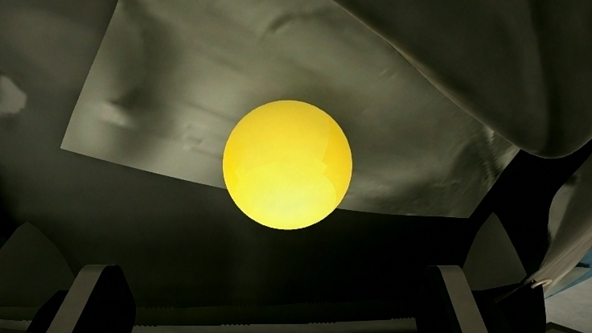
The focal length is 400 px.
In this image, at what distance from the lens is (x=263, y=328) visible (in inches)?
6.83

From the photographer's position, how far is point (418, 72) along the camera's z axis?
157mm

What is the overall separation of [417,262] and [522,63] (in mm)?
169

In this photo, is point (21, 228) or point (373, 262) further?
point (373, 262)

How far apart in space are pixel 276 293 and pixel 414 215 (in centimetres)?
11.7

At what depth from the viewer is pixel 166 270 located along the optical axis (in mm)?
266

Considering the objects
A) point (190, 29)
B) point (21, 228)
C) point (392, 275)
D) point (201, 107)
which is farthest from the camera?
point (392, 275)

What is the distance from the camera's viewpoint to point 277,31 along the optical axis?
5.75 inches

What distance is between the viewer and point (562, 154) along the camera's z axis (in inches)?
5.26

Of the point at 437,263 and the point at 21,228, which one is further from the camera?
the point at 437,263

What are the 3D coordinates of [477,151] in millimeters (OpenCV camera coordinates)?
(84, -7, 186)

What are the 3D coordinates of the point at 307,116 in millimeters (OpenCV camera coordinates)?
(4, -18, 141)

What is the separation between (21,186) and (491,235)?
0.247 meters

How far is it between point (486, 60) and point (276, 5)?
7.1 centimetres

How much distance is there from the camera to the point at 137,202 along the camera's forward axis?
0.219 metres

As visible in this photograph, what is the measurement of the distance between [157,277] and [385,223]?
157 millimetres

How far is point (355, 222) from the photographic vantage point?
224 mm

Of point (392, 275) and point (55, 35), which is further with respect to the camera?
point (392, 275)

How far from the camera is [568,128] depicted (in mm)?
127

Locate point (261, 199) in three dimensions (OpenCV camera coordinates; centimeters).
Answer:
(-1.2, 1.1, 13.7)

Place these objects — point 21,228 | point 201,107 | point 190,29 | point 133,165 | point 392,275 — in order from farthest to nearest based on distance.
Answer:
point 392,275, point 21,228, point 133,165, point 201,107, point 190,29

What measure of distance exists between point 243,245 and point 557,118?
0.582 ft

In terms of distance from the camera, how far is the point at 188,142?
0.183m
